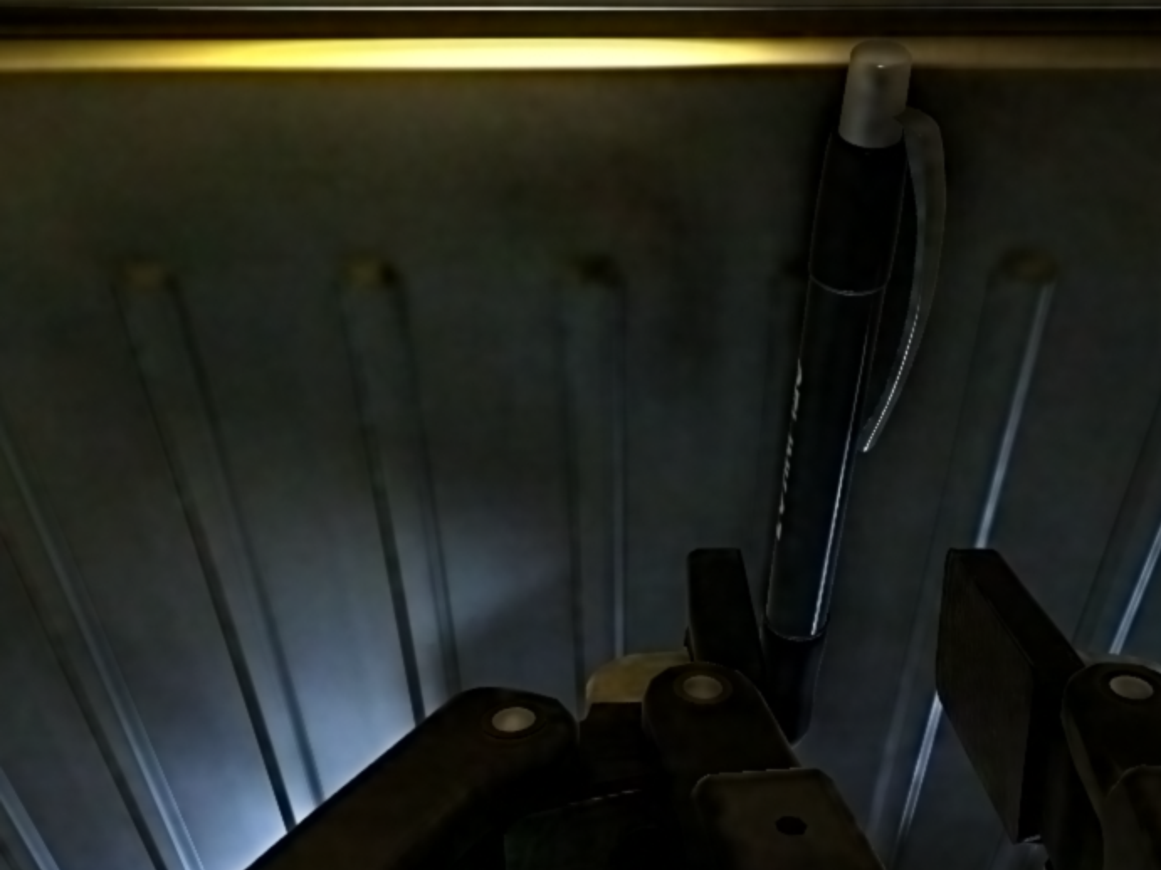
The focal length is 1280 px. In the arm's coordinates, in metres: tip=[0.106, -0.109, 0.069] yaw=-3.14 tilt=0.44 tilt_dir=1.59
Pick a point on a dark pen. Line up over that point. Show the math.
Dark pen: pixel (824, 450)
Where the gripper would land: (816, 523)
Error right in the picture ≈ -0.001 m
Error up in the picture ≈ 0.014 m
Picture right, in the arm's axes = (cos(yaw), sin(yaw)) = (cos(-3.14), sin(-3.14)) = (-1.000, -0.002)
Picture up, in the arm's axes = (-sin(yaw), cos(yaw)) = (0.002, -1.000)
Move = error right × picture right + error up × picture up = -0.001 × (-1.000, -0.002) + 0.014 × (0.002, -1.000) = (0.001, -0.014) m
New position = tip + move = (0.106, -0.109) + (0.001, -0.014) = (0.107, -0.123) m
Length of the move = √(0.001² + (-0.014)²) = 0.014 m
Lined up before the move (within 0.02 m)? 0.014 < 0.02, so yes
